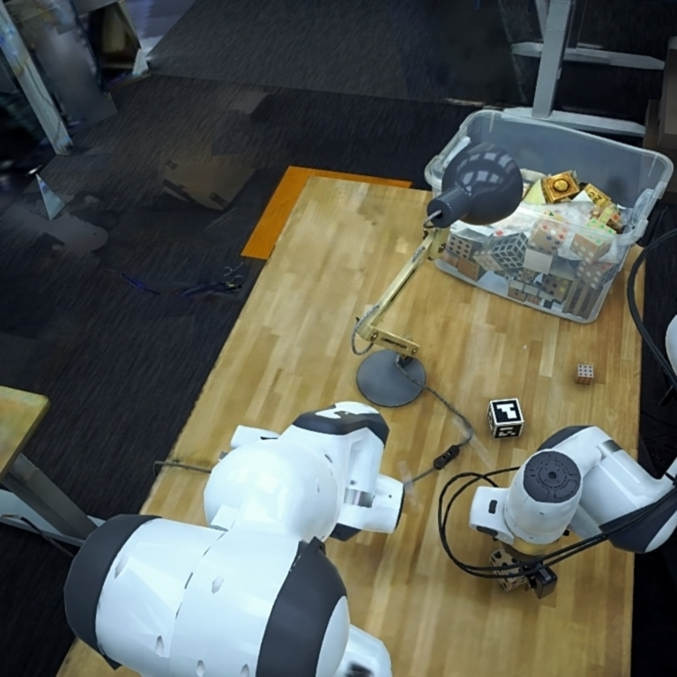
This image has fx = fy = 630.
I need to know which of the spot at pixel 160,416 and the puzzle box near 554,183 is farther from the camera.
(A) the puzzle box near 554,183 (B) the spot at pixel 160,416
(B)
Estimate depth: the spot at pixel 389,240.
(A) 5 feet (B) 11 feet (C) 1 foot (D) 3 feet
(A)
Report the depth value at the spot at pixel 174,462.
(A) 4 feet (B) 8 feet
(A)
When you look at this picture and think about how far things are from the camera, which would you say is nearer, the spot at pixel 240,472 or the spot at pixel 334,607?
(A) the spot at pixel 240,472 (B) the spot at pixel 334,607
(B)
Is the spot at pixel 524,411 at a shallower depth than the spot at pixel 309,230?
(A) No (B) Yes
(B)
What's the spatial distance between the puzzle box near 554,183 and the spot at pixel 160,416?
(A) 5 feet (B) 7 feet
(A)
